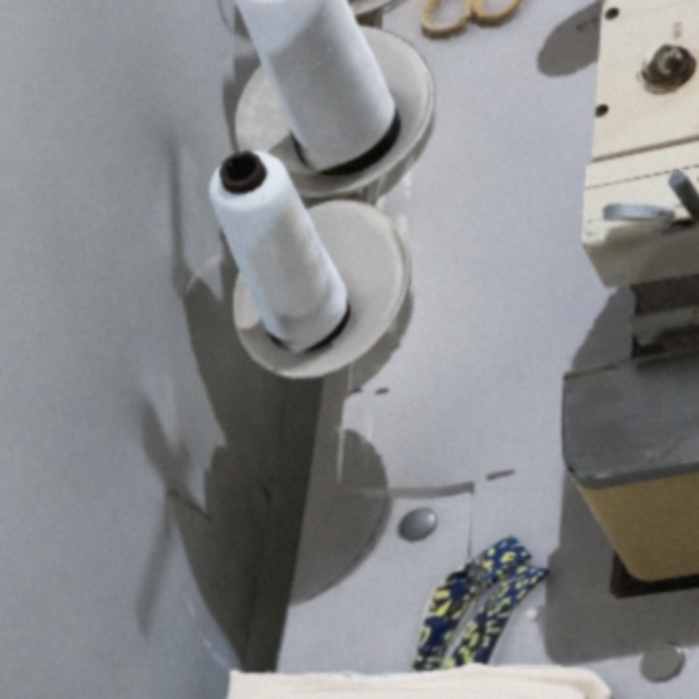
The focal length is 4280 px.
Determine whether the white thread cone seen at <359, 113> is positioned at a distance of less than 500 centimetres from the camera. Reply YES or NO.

YES.

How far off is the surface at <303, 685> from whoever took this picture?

Maybe 232 centimetres.

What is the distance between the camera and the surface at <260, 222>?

Around 232 centimetres.

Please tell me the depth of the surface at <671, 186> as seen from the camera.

Close to 221 centimetres.

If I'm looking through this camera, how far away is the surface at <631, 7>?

235 centimetres from the camera.

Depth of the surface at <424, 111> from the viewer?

249 centimetres.

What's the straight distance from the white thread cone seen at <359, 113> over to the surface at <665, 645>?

About 36 centimetres.

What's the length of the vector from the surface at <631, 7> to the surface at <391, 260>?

20 centimetres or so.

